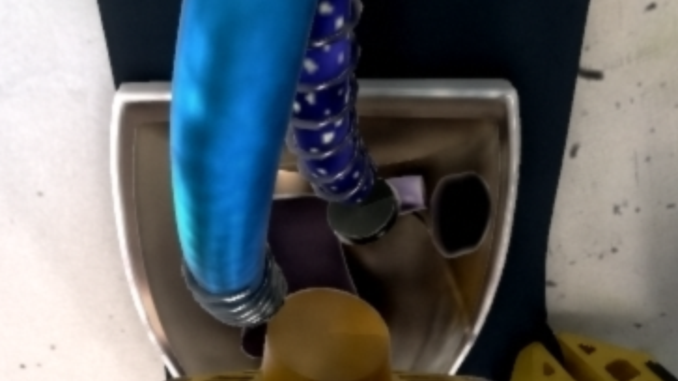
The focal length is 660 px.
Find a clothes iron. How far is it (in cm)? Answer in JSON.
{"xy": [251, 189], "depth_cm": 7.0}
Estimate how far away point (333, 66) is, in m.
0.100
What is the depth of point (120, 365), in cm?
29.4
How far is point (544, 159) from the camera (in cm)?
24.3
